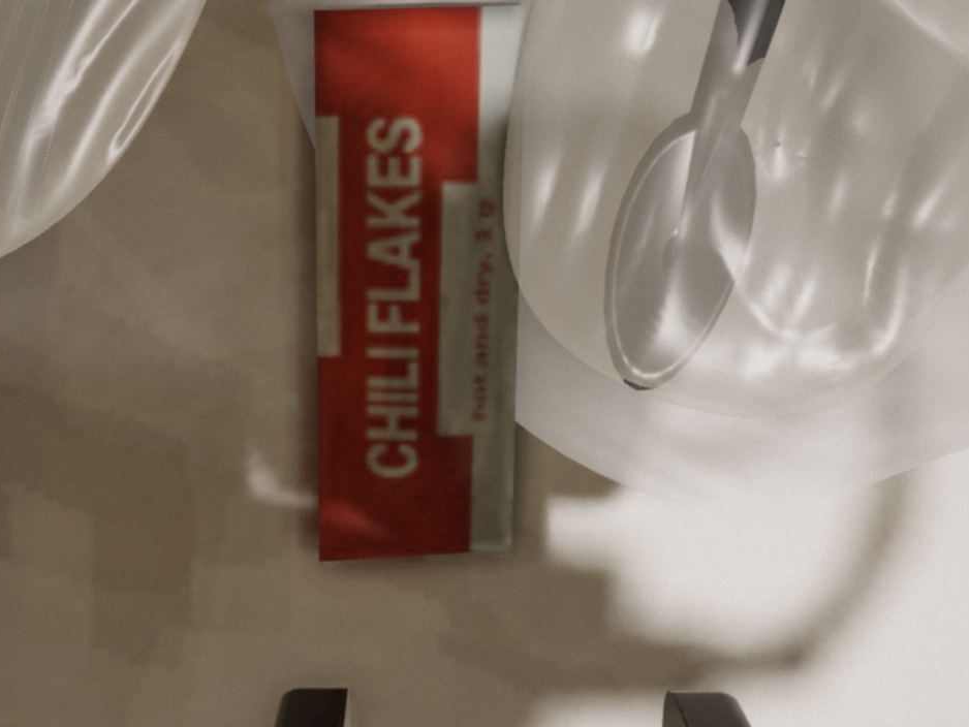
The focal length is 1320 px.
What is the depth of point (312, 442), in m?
0.166
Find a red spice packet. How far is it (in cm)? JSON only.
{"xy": [376, 245], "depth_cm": 15.7}
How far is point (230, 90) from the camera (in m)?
0.156
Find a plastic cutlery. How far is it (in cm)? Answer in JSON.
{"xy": [19, 154], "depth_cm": 14.9}
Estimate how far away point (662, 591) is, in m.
0.172
